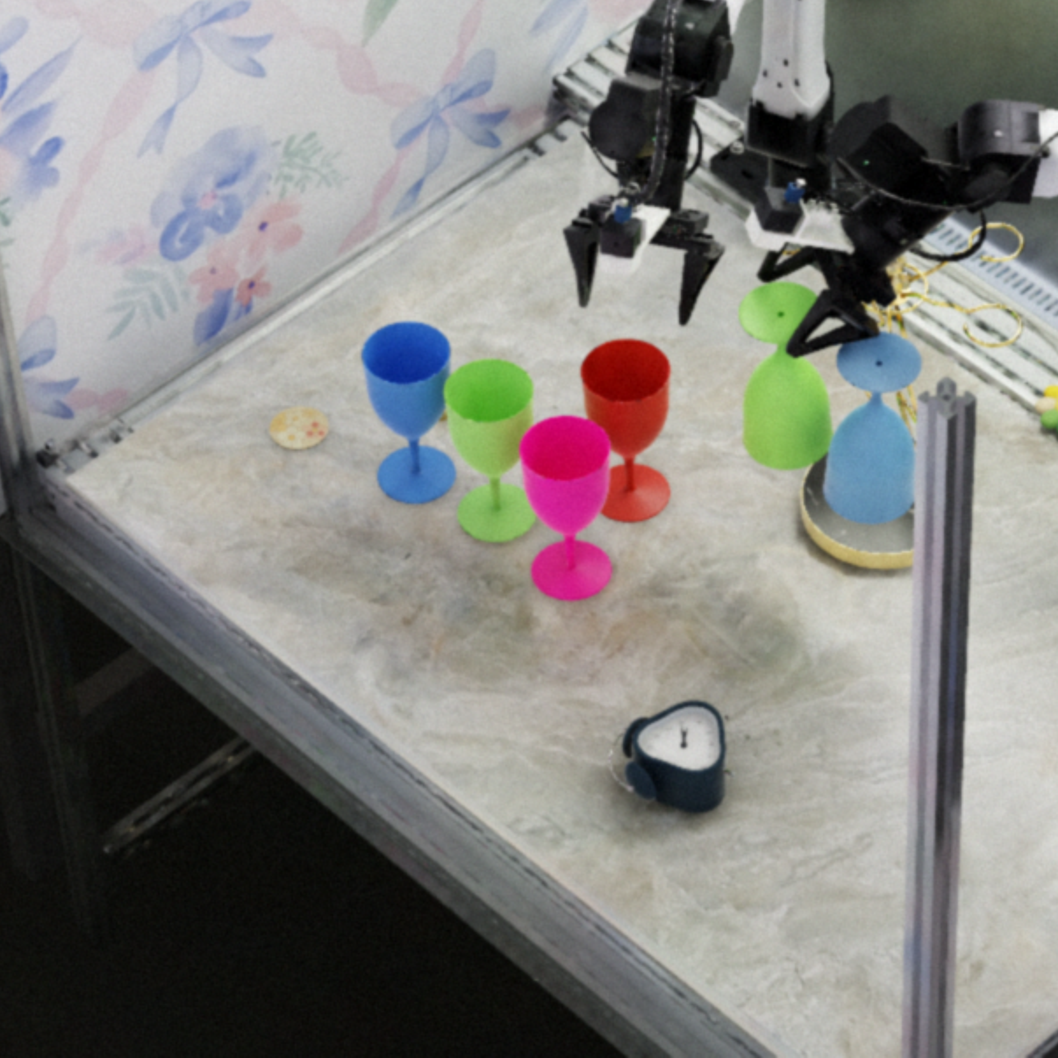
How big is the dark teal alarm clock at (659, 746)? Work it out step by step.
True size: about 10.3 cm
Edge pixels: (620, 735), (726, 766)
Apparent size = sqrt((726 - 620)^2 + (766 - 735)^2) = 110 px
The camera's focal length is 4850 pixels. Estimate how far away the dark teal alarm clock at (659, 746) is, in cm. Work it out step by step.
Distance from the camera = focal length * true size / apparent size = 4850 * 10.3 / 110 = 454.1 cm
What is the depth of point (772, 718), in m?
4.378
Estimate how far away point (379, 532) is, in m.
4.561
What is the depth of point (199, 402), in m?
4.693
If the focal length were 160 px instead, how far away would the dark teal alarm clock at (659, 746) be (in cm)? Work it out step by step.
Distance from the camera = focal length * true size / apparent size = 160 * 10.3 / 110 = 15.0 cm
